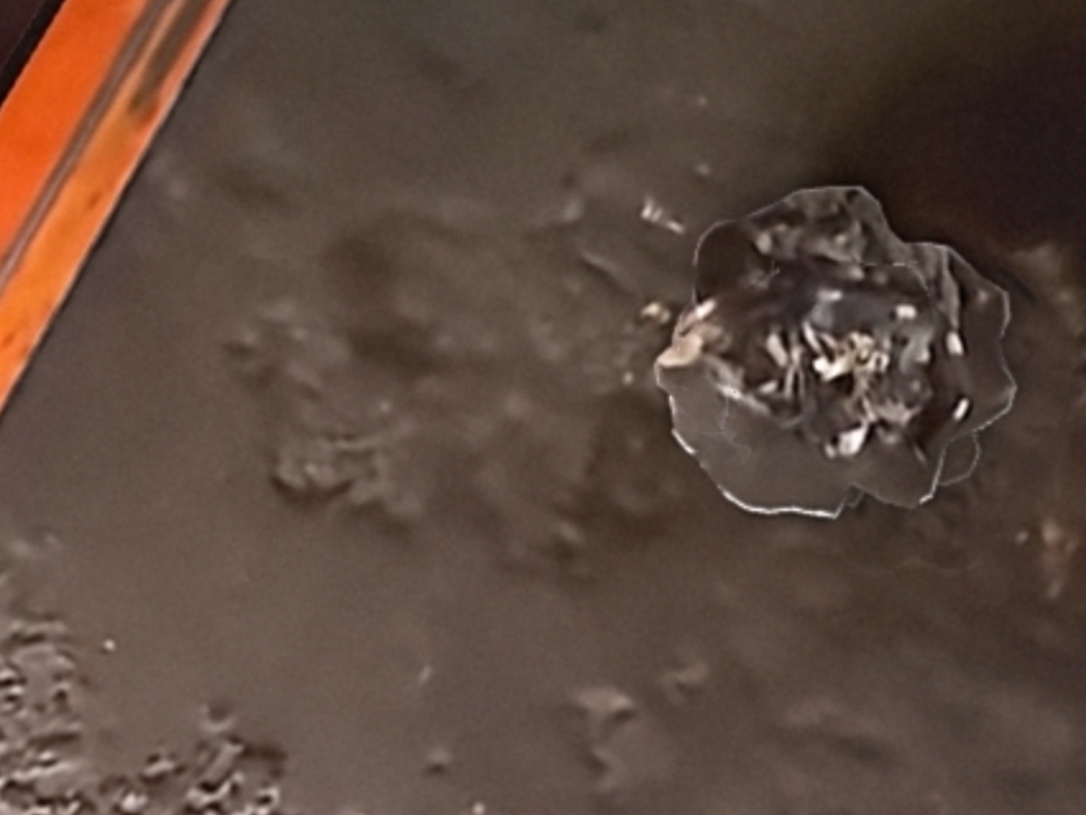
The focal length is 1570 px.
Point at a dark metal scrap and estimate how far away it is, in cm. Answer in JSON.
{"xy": [818, 302], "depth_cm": 50.5}
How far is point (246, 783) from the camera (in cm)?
49.1
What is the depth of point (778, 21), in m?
0.592
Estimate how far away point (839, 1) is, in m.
0.594
